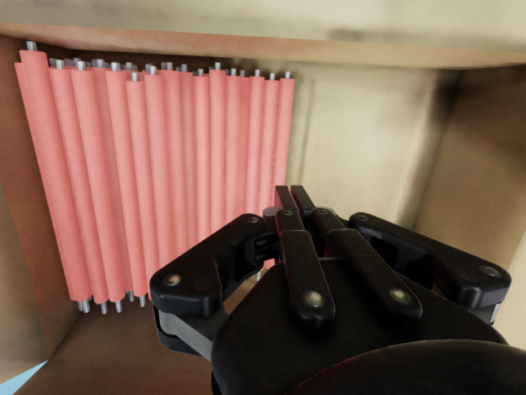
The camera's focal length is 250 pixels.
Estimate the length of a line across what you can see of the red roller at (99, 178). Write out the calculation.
Real span ≈ 24.4 cm
Opposite edges: (80, 60), (122, 310)
Apparent span = √((122 − 80)² + (310 − 60)²) = 254 px
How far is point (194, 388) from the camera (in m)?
0.214
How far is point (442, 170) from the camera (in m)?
0.256
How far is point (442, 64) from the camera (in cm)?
20.8
